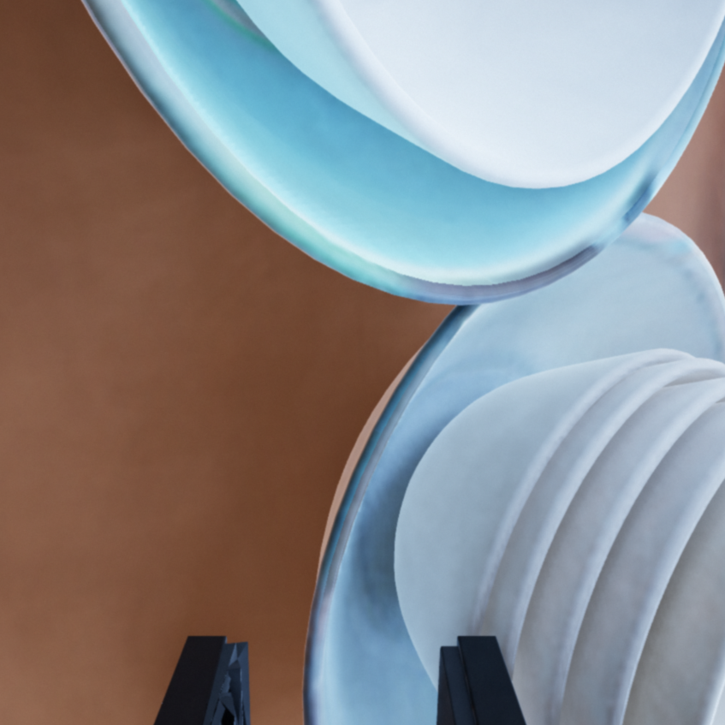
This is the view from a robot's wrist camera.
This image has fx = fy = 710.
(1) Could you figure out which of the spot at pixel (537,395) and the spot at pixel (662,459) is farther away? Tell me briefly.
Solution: Probably the spot at pixel (537,395).
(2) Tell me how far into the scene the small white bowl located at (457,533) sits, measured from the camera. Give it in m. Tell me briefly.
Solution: I'd say 0.144 m.
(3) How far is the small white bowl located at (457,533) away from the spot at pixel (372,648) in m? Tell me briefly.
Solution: I get 0.061 m.
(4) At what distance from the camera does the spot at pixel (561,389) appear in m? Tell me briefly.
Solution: The depth is 0.151 m.
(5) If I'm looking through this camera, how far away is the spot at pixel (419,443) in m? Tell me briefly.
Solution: Somewhere near 0.192 m.
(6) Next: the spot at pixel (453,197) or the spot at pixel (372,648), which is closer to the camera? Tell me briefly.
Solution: Should be the spot at pixel (453,197).
